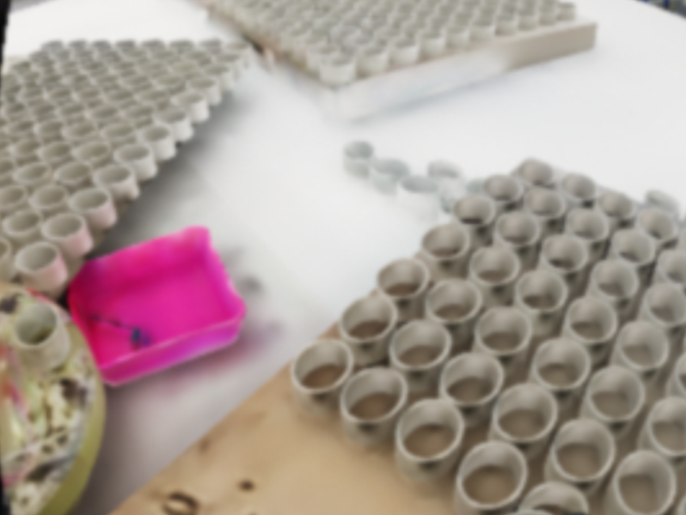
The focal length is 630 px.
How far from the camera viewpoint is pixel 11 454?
264 mm

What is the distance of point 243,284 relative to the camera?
42.3 centimetres

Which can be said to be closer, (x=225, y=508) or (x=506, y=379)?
(x=225, y=508)

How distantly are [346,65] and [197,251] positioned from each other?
0.775ft

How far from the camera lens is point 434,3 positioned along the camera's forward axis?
70.5 centimetres

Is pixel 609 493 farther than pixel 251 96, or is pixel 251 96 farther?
pixel 251 96

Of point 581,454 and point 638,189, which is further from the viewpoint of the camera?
point 638,189

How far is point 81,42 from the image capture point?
2.250ft

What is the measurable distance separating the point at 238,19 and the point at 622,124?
45.9cm

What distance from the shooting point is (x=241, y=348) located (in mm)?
379

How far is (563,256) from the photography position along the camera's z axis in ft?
1.212

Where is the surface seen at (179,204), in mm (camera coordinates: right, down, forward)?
(-133, -42, 499)

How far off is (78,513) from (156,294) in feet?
0.538

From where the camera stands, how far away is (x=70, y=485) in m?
0.262

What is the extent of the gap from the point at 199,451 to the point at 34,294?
0.153 meters

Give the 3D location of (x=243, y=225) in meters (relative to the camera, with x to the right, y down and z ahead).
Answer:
(-0.075, -0.024, 0.474)

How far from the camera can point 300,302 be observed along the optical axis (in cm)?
40.8
